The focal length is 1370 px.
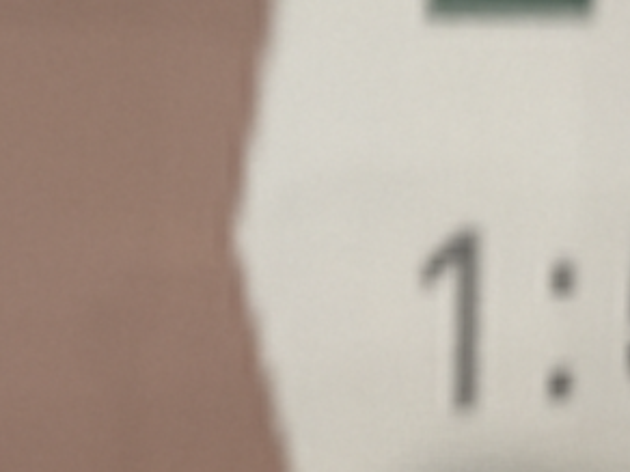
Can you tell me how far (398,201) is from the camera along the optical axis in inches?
3.84

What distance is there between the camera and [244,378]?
0.094 m

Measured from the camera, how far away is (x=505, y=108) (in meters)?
0.100

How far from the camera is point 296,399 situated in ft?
0.315

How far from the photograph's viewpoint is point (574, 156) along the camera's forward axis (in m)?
0.103

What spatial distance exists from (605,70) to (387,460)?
0.108ft

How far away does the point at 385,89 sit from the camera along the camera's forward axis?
0.315 ft

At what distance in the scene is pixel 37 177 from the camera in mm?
87

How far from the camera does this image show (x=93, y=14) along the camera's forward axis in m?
0.087

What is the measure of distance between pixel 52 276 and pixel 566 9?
0.138 feet

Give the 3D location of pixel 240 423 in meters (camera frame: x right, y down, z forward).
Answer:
(-0.005, 0.013, 0.094)

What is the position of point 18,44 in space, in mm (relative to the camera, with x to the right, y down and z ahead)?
(-19, -12, 85)

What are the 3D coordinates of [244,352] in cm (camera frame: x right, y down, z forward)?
(-0.5, 0.8, 9.4)

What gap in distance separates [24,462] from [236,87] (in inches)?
1.12

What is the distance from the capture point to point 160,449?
92 mm
